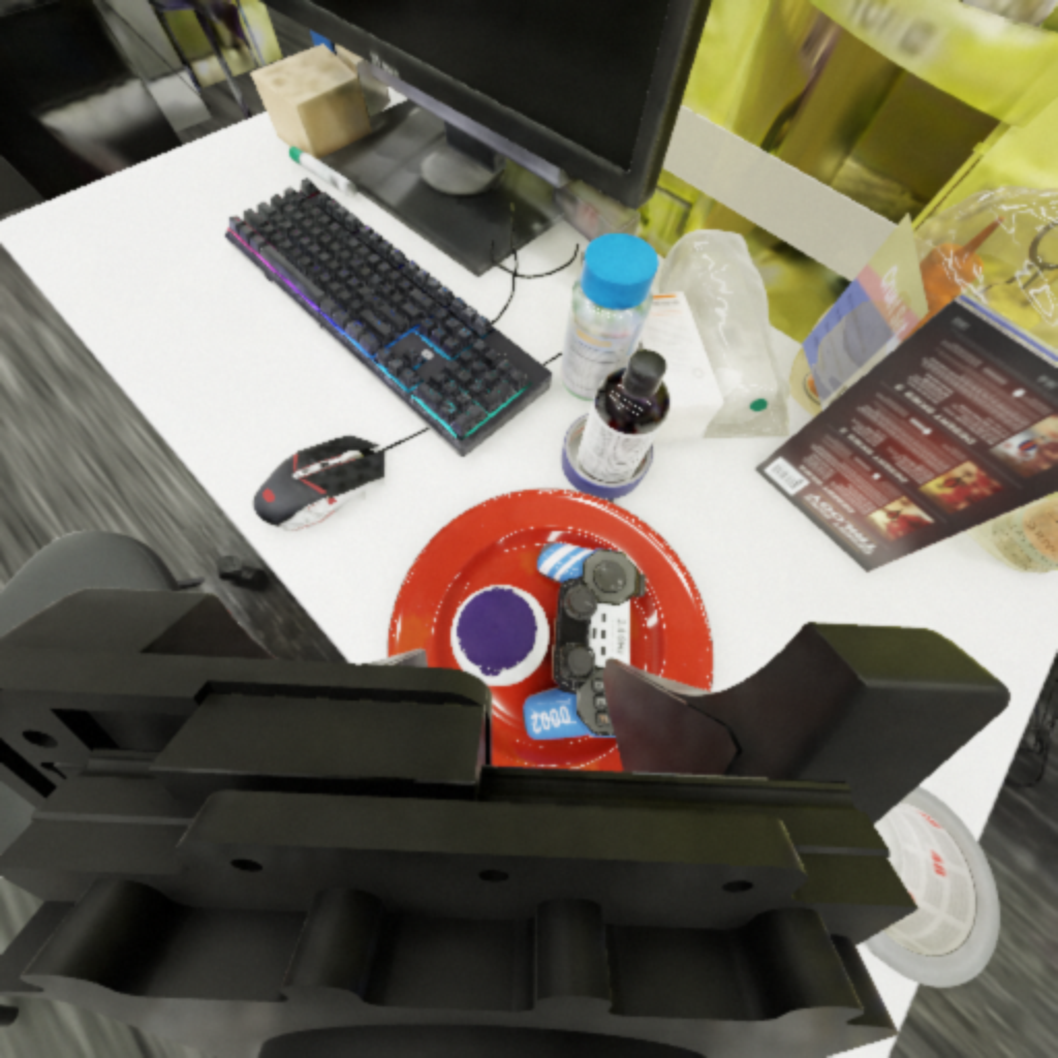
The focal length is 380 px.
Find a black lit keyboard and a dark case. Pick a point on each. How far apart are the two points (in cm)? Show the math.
Black lit keyboard: at (375, 282), depth: about 42.8 cm
Dark case: at (926, 434), depth: about 28.8 cm
Gap in the image plane: about 51.5 cm
Depth gap = 42.8 - 28.8 = 14.0 cm
Distance = sqrt(gap in the image plane^2 + depth gap^2) = sqrt(51.5^2 + 14.0^2) = 53.4 cm
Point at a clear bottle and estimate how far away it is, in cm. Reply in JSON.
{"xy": [592, 344], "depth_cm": 34.3}
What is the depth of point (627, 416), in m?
0.283
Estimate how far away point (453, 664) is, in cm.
31.4
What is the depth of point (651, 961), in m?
0.035
